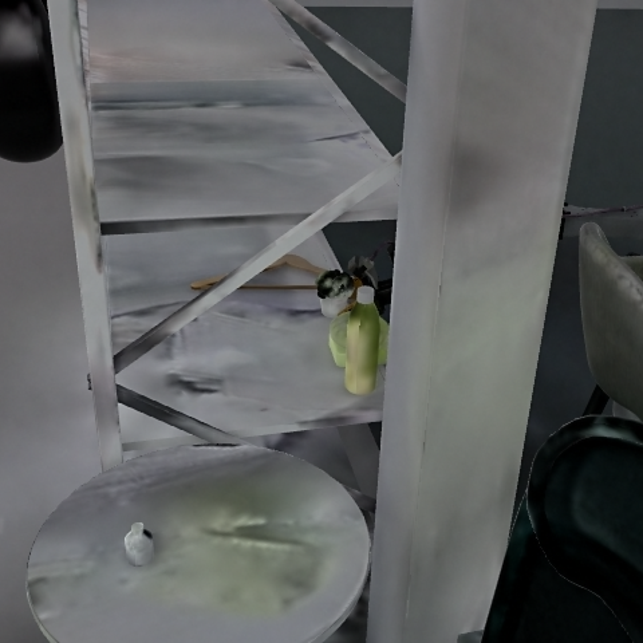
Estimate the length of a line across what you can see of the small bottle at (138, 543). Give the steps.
Physical span ≈ 6.8 cm
Opposite edges: (136, 522), (141, 566)
Span in the image = √((141 − 136)² + (566 − 522)²) = 44 px
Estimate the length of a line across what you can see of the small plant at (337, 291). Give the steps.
Physical span ≈ 8.3 cm
Opposite edges: (319, 296), (354, 288)
Span in the image = √((354 − 319)² + (296 − 288)²) = 36 px
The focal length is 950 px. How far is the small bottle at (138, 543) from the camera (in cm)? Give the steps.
Depth = focal length × physical span / span in the image = 950 × 6.8 / 44 = 146.8 cm
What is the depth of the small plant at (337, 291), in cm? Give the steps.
Depth = focal length × physical span / span in the image = 950 × 8.3 / 36 = 219.0 cm
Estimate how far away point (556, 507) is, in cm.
102.7
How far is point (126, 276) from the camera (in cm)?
224.2
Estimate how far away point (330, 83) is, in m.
2.246
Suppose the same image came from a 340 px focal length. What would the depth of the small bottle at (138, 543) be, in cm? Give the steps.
Depth = focal length × physical span / span in the image = 340 × 6.8 / 44 = 52.5 cm
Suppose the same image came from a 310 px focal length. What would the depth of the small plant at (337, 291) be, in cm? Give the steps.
Depth = focal length × physical span / span in the image = 310 × 8.3 / 36 = 71.5 cm
